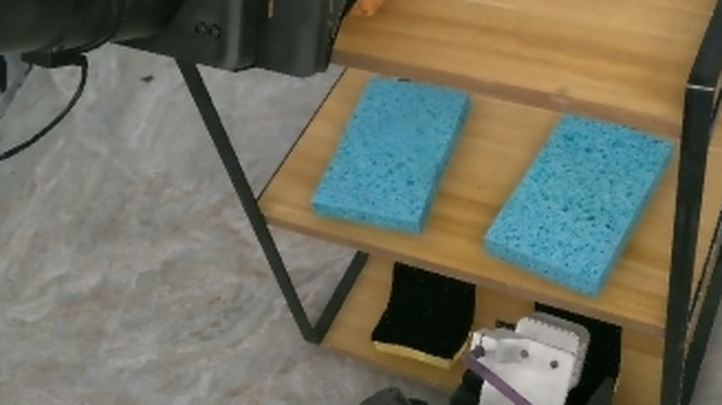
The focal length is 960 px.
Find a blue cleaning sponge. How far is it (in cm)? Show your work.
Pixel: (412, 137)
Endpoints: (343, 135), (444, 174)
Span in pixels = √((444 - 343)² + (174 - 135)²) = 108 px
Physical span ≈ 7.6 cm
Depth = focal length · physical span / span in pixels = 960 · 7.6 / 108 = 67.6 cm
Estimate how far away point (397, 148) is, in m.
0.643
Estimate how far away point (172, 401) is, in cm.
76.2
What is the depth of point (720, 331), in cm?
74.3
